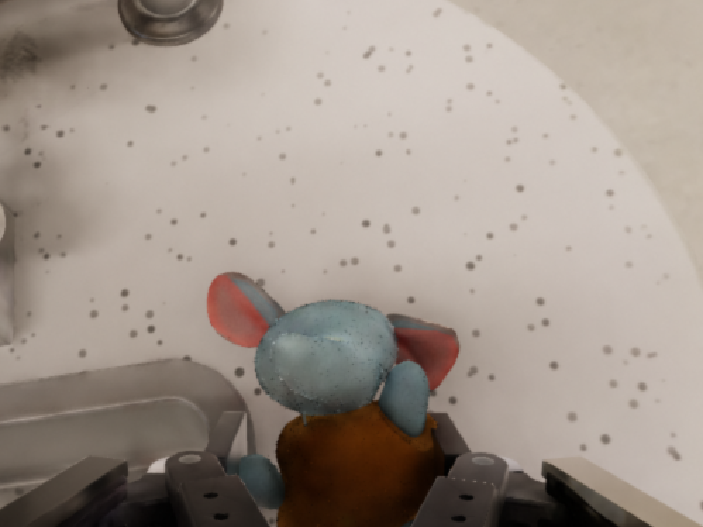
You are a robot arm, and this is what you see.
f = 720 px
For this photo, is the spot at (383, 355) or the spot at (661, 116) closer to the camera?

The spot at (383, 355)

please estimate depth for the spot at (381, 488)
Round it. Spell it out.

Seventeen centimetres

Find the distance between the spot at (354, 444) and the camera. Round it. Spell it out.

Seventeen centimetres

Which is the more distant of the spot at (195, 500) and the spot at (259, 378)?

The spot at (259, 378)

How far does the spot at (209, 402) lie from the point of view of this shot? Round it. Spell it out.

Twenty-four centimetres

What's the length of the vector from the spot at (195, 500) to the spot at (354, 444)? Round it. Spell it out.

Six centimetres

